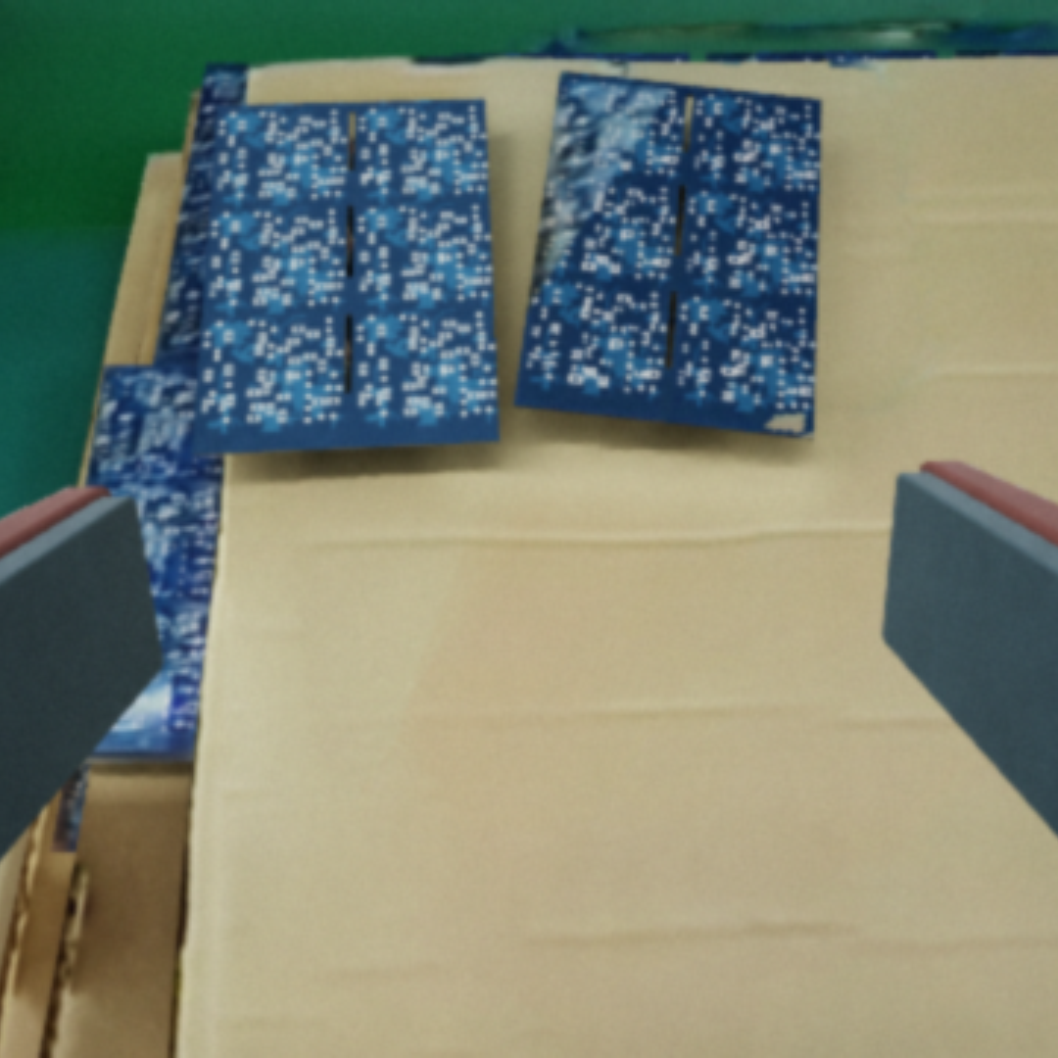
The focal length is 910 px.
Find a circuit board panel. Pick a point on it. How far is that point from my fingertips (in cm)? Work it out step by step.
Where the fingertips would meet: pixel (525, 530), depth: about 11.0 cm
Circuit board panel: pixel (412, 280), depth: about 30.4 cm
Forward = object depth - fingertip depth = 30.4 - 11.0 = 19.4 cm
Right of the fingertips: about -4.7 cm
Down from the fingertips: about -8.3 cm
Distance = sqrt(forward^2 + right^2 + down^2) = sqrt(19.4^2 + (-4.7)^2 + (-8.3)^2) = 21.6 cm
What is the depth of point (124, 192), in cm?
45.2
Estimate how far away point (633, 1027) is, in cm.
25.5
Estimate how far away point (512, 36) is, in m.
0.491
